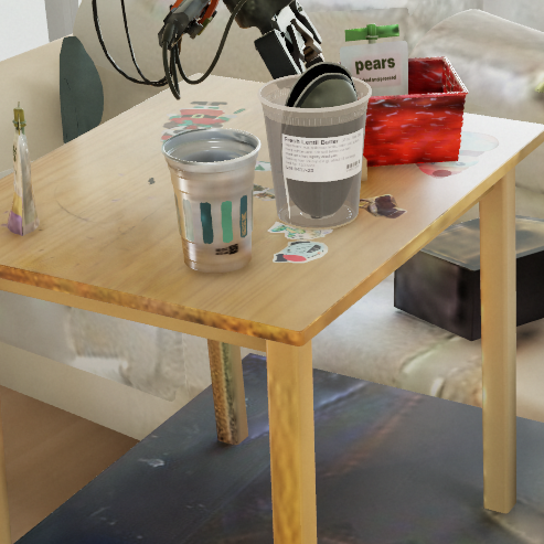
What is the distance between the camera and point (195, 459)?
(A) 236 cm (B) 471 cm (C) 664 cm (D) 334 cm
A
Point (322, 168) or point (113, 476): which one is nearer the camera?
(A) point (322, 168) (B) point (113, 476)
A
camera to the food pouch at (20, 216) distance pls
(A) 40 cm (B) 176 cm (C) 84 cm
B
Find the distance between the silver cup at (208, 169) and the red box at (428, 137).
(A) 75 cm (B) 38 cm
B
